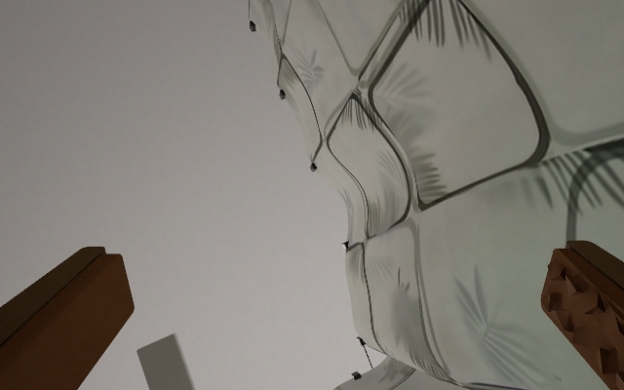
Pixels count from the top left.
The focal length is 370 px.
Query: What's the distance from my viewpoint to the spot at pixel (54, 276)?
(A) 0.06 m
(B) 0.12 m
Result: (A) 0.06 m
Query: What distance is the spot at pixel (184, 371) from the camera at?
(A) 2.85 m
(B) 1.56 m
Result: (B) 1.56 m
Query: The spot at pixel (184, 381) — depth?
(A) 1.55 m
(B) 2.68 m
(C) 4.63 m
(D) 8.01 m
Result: (A) 1.55 m
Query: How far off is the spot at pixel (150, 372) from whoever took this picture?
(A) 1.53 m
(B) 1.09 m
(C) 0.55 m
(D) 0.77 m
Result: (A) 1.53 m
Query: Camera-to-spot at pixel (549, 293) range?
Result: 0.06 m
